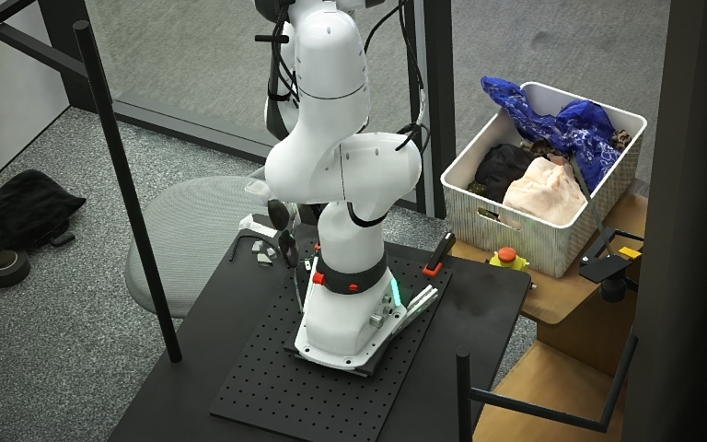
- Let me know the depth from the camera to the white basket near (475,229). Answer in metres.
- ~2.49 m
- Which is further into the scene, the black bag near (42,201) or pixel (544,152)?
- the black bag near (42,201)
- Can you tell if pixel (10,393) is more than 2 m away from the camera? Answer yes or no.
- yes
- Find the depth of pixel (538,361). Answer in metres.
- ~3.15 m
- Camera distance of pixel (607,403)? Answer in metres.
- ~1.93 m
